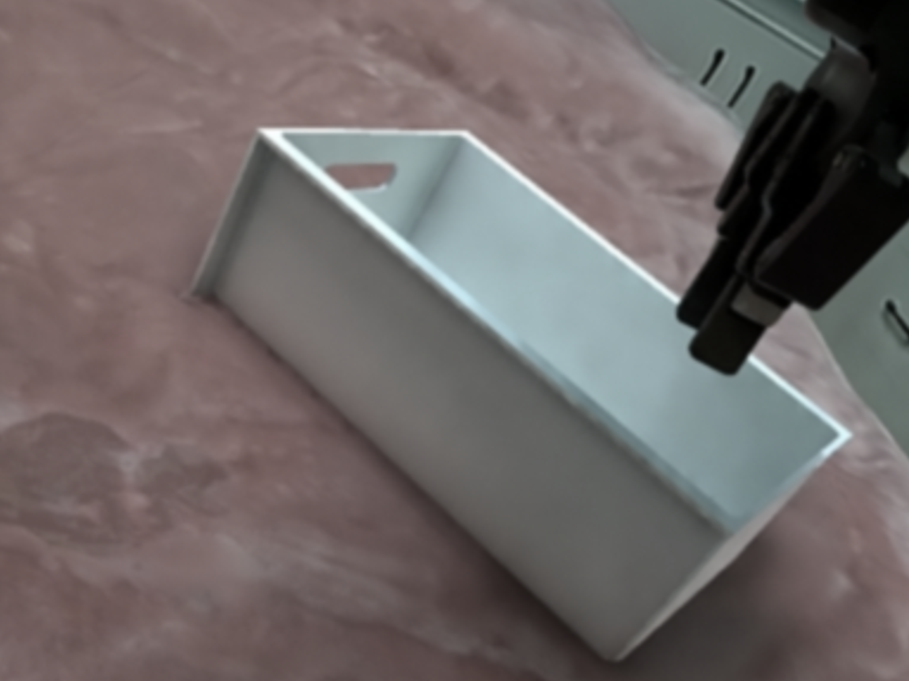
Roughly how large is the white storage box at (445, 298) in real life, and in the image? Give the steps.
True size ≈ 29.4 cm
Opposite edges: (256, 131), (737, 555)
Size in the image = √((737 − 256)² + (555 − 131)²) = 641 px
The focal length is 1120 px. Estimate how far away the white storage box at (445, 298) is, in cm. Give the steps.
Depth = focal length × true size / size in the image = 1120 × 29.4 / 641 = 51.4 cm
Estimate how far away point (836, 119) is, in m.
0.401
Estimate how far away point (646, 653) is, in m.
0.529
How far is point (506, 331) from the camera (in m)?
0.492
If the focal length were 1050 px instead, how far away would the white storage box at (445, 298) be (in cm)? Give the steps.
Depth = focal length × true size / size in the image = 1050 × 29.4 / 641 = 48.2 cm
